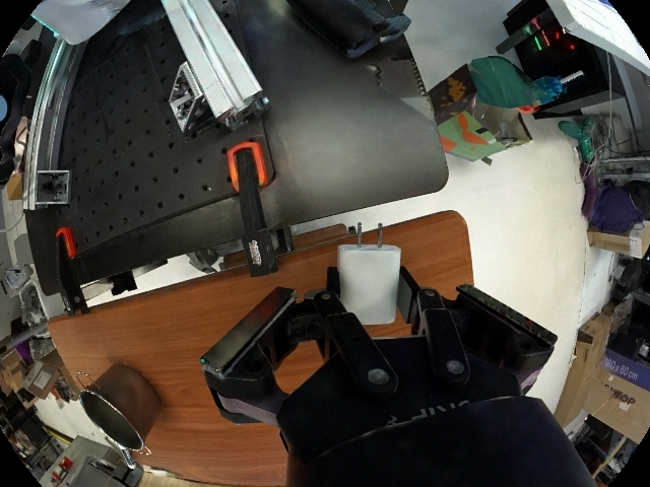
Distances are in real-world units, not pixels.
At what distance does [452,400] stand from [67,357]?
0.493 meters

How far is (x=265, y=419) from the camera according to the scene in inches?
2.72

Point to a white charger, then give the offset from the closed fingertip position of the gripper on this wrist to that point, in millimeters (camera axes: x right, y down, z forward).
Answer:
(374, 295), offset (3, 8, -19)

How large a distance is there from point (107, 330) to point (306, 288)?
0.256 metres

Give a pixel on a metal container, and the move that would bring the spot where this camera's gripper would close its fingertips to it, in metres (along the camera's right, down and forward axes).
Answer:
(136,398), offset (-0.238, 0.150, 0.028)

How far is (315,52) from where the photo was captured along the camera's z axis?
0.197m

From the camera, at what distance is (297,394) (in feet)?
0.222

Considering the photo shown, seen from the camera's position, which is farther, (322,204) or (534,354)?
(322,204)

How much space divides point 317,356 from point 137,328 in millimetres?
198

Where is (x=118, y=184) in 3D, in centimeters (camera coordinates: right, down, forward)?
(-21.3, -6.1, 20.0)

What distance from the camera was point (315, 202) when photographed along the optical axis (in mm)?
220

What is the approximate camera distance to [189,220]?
0.723 ft

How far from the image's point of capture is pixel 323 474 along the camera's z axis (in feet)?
0.112

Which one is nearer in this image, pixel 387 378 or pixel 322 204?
pixel 387 378

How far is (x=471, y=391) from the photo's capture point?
0.063 meters

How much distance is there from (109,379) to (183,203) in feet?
0.737

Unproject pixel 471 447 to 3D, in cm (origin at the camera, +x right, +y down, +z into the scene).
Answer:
(2.3, 3.2, 2.7)

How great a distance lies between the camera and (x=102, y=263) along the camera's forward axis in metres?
0.226

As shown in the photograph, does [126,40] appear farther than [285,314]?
Yes
